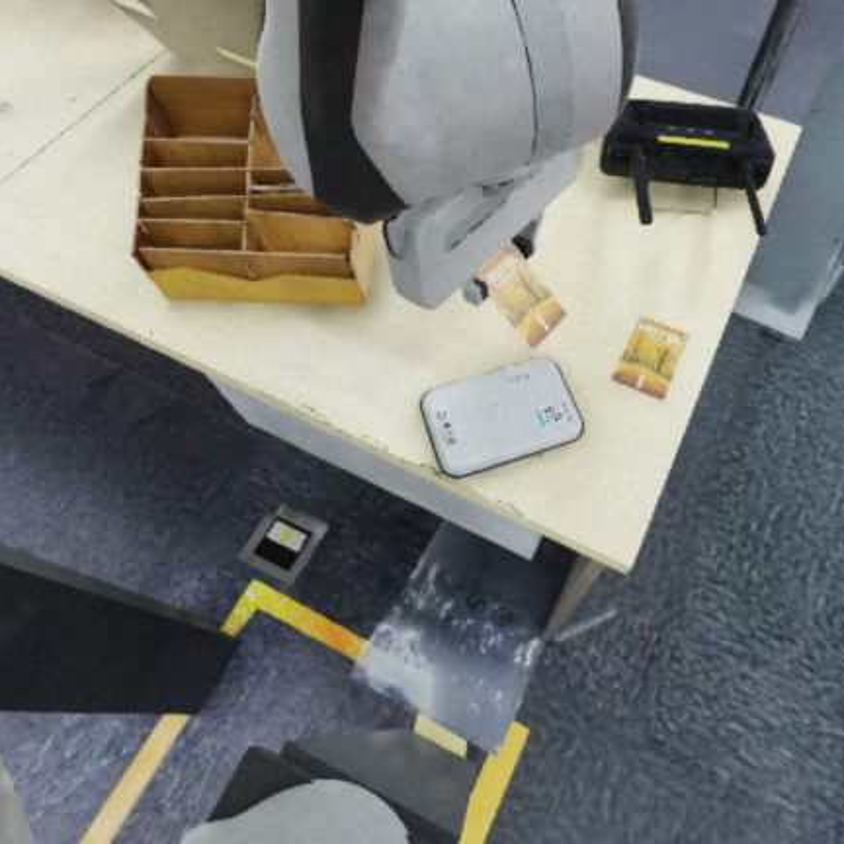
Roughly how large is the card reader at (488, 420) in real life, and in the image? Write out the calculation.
Physical size ~ 13.1 cm
Endpoints: (430, 439), (570, 394)
Size in the image = sqrt((570 - 430)**2 + (439 - 394)**2) = 147 px
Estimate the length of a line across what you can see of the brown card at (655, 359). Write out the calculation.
Physical size ~ 5.4 cm
Endpoints: (625, 347), (677, 368)
Size in the image = sqrt((677 - 625)**2 + (368 - 347)**2) = 56 px
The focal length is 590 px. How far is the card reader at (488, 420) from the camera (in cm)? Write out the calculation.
Distance = focal length * physical size / size in the image = 590 * 13.1 / 147 = 52.6 cm
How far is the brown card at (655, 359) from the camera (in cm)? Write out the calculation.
Distance = focal length * physical size / size in the image = 590 * 5.4 / 56 = 56.9 cm
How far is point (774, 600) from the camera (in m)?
1.190
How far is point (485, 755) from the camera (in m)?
1.060
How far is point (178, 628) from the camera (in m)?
0.911
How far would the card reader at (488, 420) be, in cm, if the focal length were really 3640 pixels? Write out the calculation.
Distance = focal length * physical size / size in the image = 3640 * 13.1 / 147 = 324.4 cm
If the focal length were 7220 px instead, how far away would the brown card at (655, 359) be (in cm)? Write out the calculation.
Distance = focal length * physical size / size in the image = 7220 * 5.4 / 56 = 696.2 cm
